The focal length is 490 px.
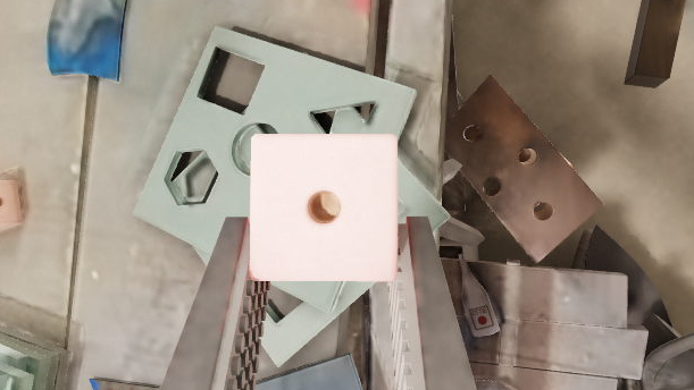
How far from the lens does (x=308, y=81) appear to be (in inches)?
9.75

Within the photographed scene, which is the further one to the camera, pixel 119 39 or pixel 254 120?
pixel 119 39

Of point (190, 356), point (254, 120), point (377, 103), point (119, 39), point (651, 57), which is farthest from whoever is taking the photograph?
point (651, 57)

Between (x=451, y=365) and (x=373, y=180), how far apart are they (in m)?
0.037

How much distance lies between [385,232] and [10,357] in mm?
285

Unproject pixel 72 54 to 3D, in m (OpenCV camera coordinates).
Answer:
(-0.177, -0.091, 0.314)

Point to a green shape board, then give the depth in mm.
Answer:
(297,78), 250 mm

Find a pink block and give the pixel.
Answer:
(342,222)

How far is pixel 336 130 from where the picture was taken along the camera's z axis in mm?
250

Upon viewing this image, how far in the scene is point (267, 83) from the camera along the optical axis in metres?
0.255

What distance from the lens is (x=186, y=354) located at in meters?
0.083

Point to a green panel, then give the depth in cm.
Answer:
(13,358), 28.3 cm

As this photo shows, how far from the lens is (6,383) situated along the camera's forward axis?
263 mm

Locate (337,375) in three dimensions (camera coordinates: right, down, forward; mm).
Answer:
(-4, 91, 249)

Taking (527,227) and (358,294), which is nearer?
(358,294)

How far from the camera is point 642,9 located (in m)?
0.691

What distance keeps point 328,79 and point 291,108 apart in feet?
0.080

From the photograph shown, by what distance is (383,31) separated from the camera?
74.3 cm

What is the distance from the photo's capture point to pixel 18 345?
0.993ft

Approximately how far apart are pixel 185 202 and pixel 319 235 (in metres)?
0.199

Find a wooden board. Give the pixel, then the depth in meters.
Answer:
(570, 202), 0.505 meters
